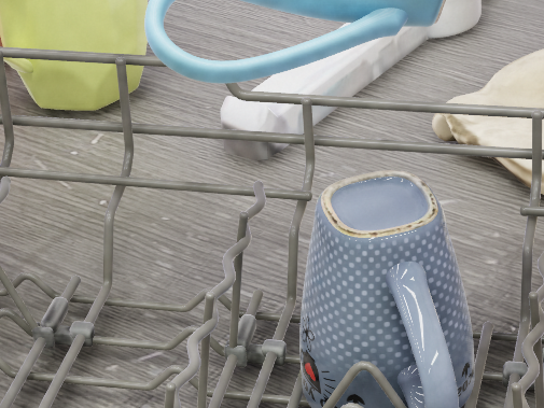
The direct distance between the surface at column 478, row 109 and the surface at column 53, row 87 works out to 27.8 centimeters.
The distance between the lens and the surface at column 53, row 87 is 103.6 centimeters.
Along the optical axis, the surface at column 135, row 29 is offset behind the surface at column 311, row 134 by 16.2 centimeters.
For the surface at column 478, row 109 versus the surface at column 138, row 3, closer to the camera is the surface at column 478, row 109.
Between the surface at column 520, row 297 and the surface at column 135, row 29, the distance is 27.7 centimeters.
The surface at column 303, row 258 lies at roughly 90.9 centimeters from the camera.
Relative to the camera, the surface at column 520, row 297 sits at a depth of 86.9 centimeters.
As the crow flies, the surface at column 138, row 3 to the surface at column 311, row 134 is 19.7 centimeters.
